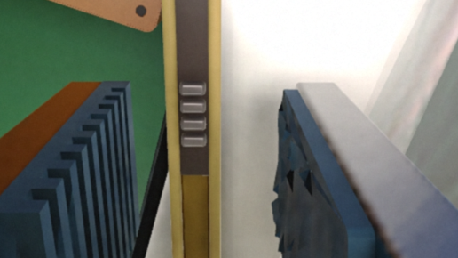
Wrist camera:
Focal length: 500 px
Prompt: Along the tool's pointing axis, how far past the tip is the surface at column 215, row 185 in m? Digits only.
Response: 0.020

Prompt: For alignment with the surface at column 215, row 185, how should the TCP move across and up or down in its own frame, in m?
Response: 0.002 right and 0.014 down

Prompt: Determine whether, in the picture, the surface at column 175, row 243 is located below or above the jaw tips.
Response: below

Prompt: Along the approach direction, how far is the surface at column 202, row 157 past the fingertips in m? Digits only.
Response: 0.021

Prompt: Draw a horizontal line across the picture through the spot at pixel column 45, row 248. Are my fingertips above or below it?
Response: above

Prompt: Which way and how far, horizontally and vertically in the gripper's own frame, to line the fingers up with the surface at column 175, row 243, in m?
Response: 0.007 left and 0.028 down

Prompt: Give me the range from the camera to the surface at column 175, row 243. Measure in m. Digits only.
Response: 0.107

